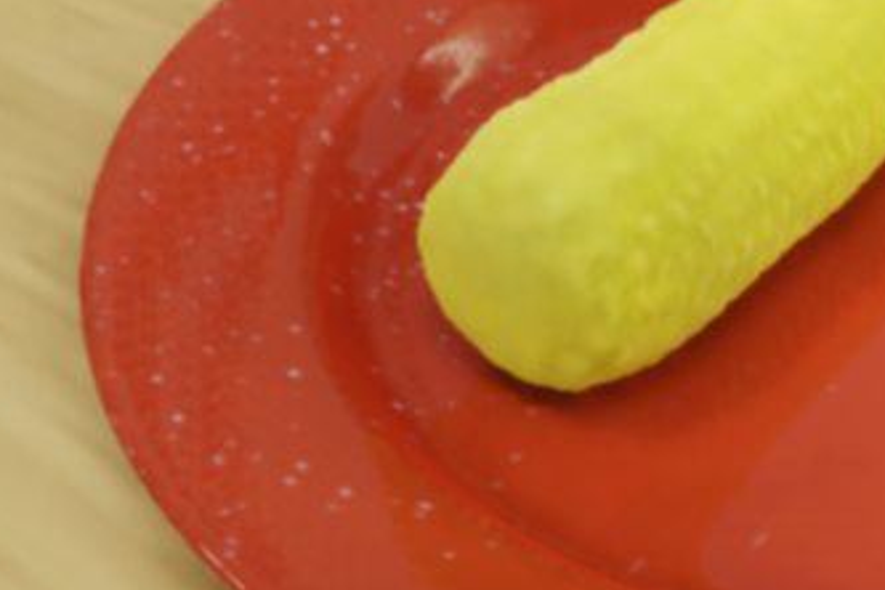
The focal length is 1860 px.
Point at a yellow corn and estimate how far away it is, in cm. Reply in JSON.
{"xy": [708, 168], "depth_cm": 27.4}
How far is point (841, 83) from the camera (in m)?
0.294
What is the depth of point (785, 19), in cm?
29.8
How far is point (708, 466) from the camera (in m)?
0.275
